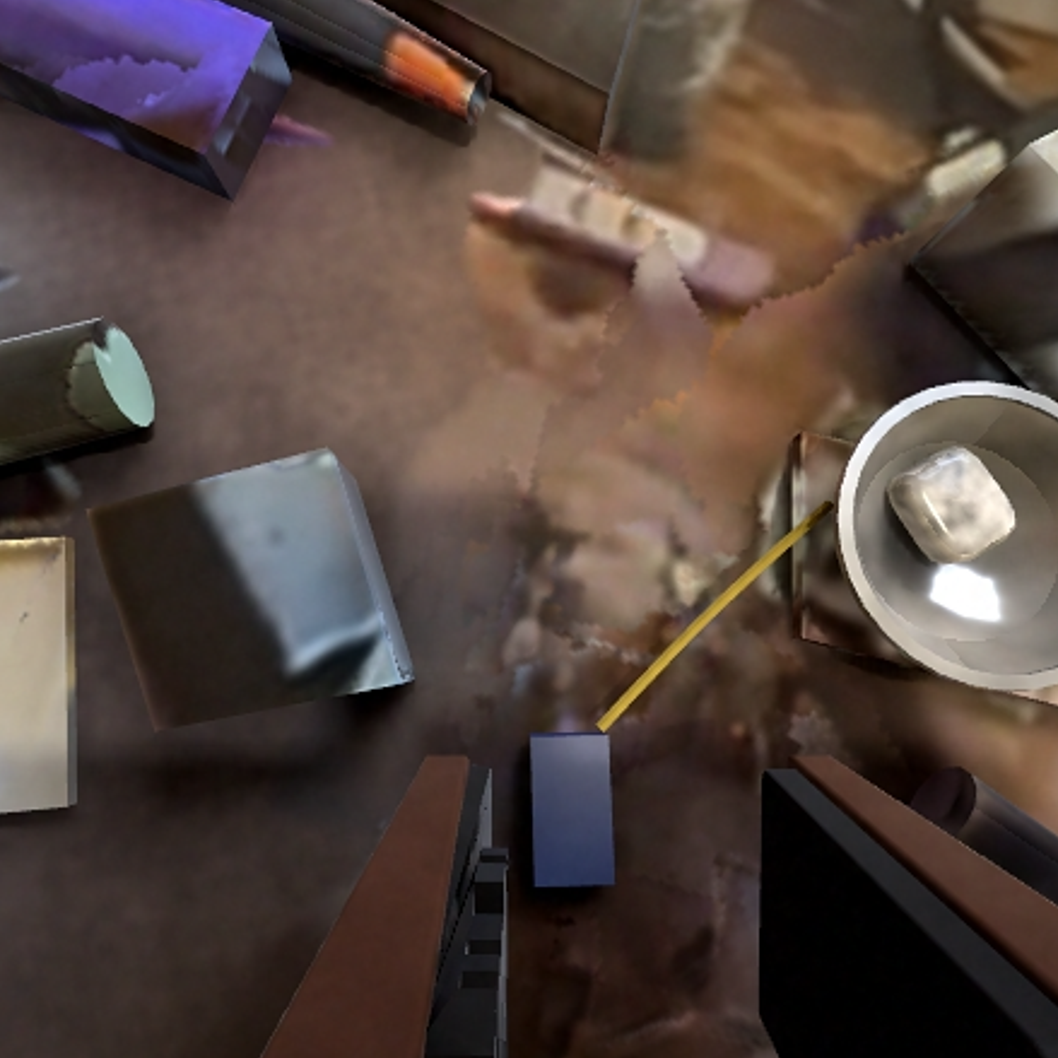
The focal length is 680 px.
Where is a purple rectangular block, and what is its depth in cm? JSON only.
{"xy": [184, 97], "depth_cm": 9.5}
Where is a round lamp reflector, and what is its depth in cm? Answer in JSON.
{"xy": [989, 504], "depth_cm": 8.5}
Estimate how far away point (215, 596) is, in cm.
7.8
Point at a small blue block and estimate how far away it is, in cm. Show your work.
Pixel: (562, 849)
Opposite edges: (569, 732), (574, 886)
Size in the image = √((574 − 569)² + (886 − 732)²) = 154 px
Physical size ≈ 1.9 cm
Depth = focal length × physical size ÷ size in the image = 680 × 1.9 ÷ 154 = 8.4 cm
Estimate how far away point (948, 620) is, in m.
0.087
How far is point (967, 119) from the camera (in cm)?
10.8
